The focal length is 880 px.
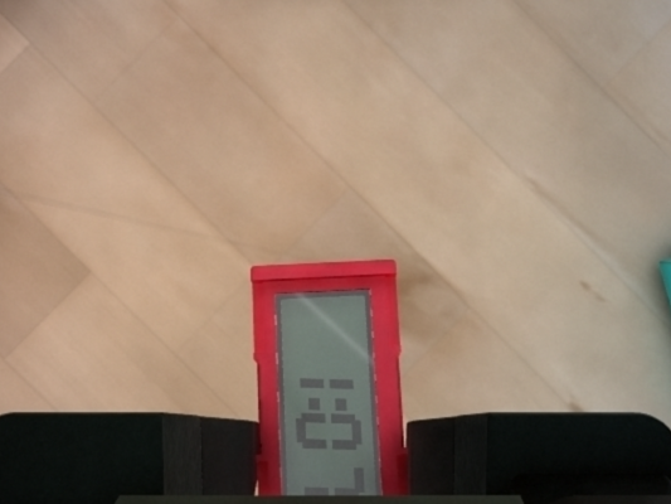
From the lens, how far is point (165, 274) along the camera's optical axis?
0.343 metres

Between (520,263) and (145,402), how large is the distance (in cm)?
15.5

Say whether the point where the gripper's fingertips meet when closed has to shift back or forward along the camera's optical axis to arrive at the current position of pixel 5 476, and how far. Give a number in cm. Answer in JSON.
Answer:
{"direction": "back", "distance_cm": 7.1}

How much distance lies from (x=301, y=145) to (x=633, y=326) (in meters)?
0.147

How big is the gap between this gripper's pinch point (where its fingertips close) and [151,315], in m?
0.157

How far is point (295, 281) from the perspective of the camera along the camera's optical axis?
0.204 metres

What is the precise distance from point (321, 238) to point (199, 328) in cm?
5.9

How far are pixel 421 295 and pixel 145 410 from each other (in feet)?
0.381

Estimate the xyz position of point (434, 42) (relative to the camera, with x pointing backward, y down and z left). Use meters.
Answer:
(-0.340, -0.081, -0.038)

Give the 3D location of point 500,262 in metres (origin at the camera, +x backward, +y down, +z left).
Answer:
(-0.343, 0.004, -0.064)

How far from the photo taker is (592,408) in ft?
1.129

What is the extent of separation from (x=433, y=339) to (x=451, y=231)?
43 millimetres

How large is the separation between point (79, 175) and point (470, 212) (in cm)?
15.1

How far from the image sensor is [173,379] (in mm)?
344

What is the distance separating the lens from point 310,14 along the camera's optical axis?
13.39 inches

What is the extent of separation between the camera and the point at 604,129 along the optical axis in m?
0.341

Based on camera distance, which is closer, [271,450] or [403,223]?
[271,450]

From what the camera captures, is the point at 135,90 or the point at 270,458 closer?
the point at 270,458

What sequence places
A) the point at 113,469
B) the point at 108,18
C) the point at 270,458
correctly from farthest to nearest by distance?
the point at 108,18
the point at 270,458
the point at 113,469

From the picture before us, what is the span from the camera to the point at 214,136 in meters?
0.341

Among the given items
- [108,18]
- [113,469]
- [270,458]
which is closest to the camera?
[113,469]

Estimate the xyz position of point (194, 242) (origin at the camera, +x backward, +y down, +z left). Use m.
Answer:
(-0.343, -0.004, 0.055)

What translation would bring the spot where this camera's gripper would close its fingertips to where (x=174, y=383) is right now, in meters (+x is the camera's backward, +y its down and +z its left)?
(-0.140, 0.009, 0.062)

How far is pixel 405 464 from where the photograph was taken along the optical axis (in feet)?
0.643

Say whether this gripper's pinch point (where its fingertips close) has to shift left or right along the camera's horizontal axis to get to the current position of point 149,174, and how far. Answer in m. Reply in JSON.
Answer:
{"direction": "left", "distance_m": 0.071}

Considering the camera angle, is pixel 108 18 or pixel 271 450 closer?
pixel 271 450

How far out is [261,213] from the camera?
342 mm
